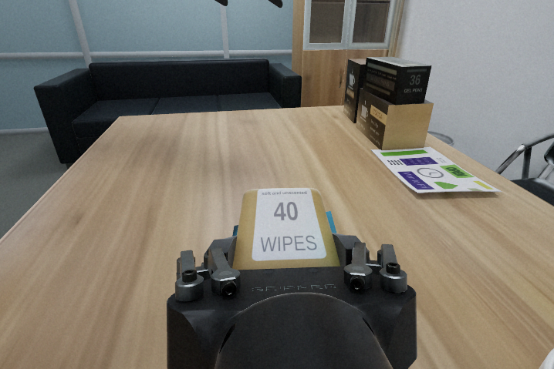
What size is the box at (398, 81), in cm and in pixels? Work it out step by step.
Real size ≈ 14.5 cm
Edge pixels: (364, 74), (427, 88)
Apparent size = √((427 - 364)² + (88 - 74)²) = 65 px
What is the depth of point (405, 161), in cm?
57.2
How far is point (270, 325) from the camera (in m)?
0.071
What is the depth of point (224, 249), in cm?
16.8
